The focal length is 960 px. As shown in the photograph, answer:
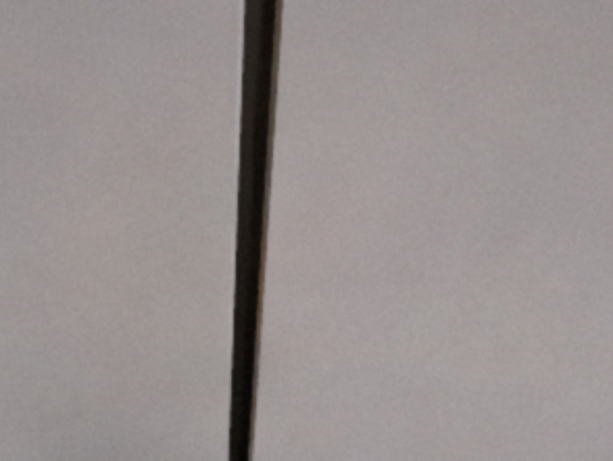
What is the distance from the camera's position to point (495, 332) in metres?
0.184

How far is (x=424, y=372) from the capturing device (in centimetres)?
18.7

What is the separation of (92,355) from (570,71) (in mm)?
90

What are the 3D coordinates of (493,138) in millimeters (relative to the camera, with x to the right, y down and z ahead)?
(28, -14, 153)

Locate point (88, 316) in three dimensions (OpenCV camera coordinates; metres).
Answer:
(-0.037, 0.014, 0.160)

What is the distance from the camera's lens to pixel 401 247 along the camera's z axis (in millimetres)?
164

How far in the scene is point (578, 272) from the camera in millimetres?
177

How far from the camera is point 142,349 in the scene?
6.61 inches

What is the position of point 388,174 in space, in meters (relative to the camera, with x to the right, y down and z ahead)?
(0.013, -0.009, 0.153)

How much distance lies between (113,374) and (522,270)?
0.247 ft

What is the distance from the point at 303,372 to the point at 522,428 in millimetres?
55

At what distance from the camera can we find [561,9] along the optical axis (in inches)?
5.54

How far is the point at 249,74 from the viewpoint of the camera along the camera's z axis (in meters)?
0.140

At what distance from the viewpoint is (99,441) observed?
18.2 centimetres

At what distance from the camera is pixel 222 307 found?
0.542 feet
